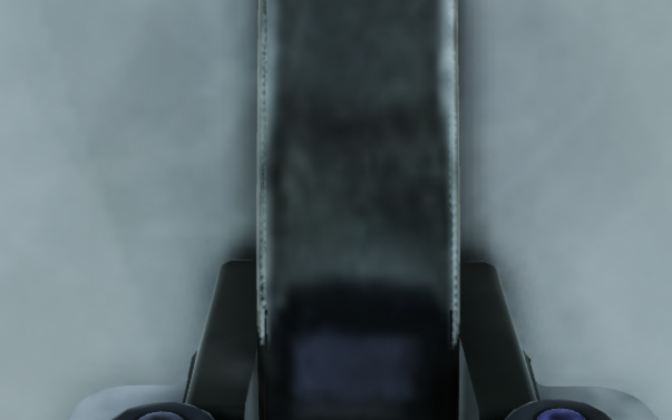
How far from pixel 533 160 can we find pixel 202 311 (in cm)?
4.5

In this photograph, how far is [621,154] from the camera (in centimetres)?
18.0

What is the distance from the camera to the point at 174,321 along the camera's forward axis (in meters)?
0.192

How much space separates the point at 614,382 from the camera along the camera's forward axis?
196mm

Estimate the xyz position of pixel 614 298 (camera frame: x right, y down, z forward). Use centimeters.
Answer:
(3.4, 1.1, 19.0)

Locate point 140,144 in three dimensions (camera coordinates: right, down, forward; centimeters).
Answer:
(-2.3, -0.8, 18.0)

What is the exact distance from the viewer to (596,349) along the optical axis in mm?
194

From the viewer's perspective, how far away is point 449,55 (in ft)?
0.525

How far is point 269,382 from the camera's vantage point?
6.42 inches

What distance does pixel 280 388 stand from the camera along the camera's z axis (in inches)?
6.43

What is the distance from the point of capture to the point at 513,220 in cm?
18.5

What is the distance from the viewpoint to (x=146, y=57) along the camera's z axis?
0.575 ft

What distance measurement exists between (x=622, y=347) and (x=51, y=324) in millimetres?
71

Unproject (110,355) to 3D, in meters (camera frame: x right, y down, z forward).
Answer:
(-0.028, 0.018, 0.195)
